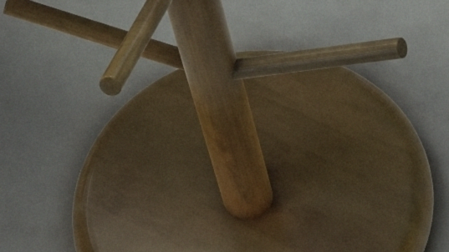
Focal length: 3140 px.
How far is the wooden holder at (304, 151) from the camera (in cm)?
144.7
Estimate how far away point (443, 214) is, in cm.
143.7
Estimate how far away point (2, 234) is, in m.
1.45
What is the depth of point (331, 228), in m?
1.42
